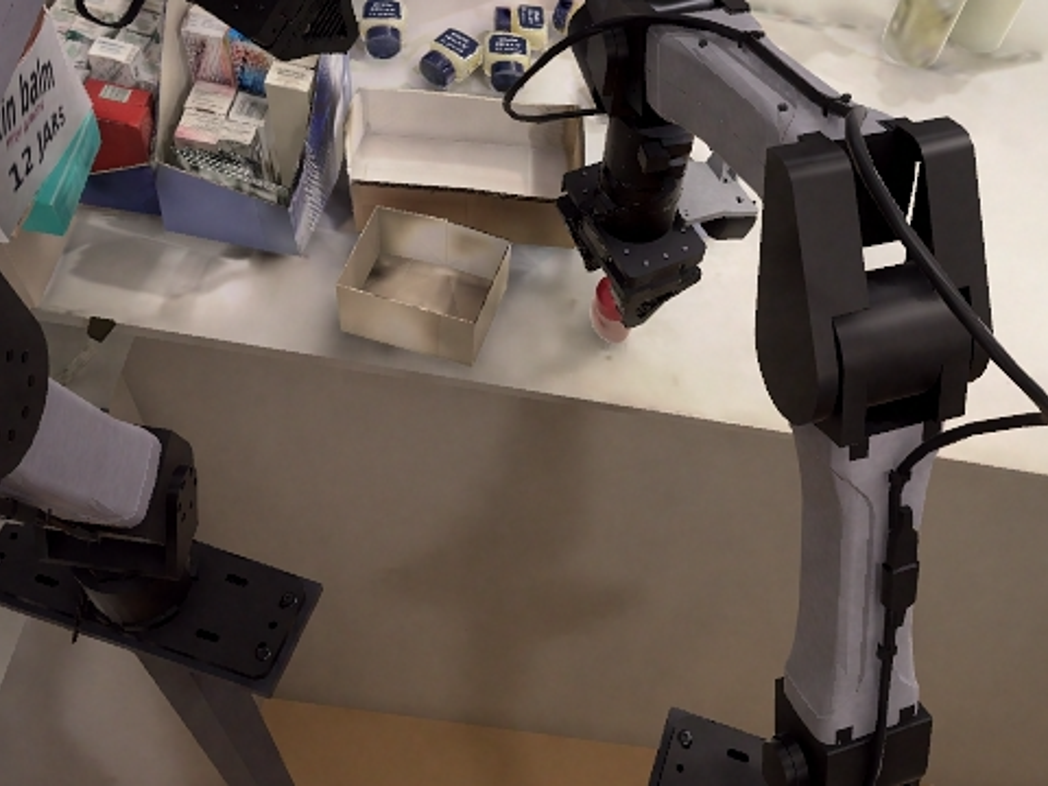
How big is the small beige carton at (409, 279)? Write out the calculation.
Real size ≈ 12.0 cm
Edges: (347, 262), (499, 305)
Size in pixels = √((499 − 347)² + (305 − 262)²) = 158 px
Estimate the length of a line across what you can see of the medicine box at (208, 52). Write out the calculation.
Real size ≈ 5.2 cm
Edges: (202, 15), (213, 82)
Size in pixels = √((213 − 202)² + (82 − 15)²) = 68 px
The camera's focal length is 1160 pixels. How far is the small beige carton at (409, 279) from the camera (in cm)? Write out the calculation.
Depth = focal length × real size / size in pixels = 1160 × 12.0 / 158 = 88.1 cm
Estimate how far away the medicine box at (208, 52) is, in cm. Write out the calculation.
Depth = focal length × real size / size in pixels = 1160 × 5.2 / 68 = 88.7 cm
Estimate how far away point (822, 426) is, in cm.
53.7
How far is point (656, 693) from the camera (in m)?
1.74
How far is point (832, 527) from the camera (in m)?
0.57
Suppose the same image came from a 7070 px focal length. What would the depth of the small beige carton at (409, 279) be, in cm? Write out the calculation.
Depth = focal length × real size / size in pixels = 7070 × 12.0 / 158 = 537.0 cm
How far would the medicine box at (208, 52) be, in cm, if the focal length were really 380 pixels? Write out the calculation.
Depth = focal length × real size / size in pixels = 380 × 5.2 / 68 = 29.1 cm
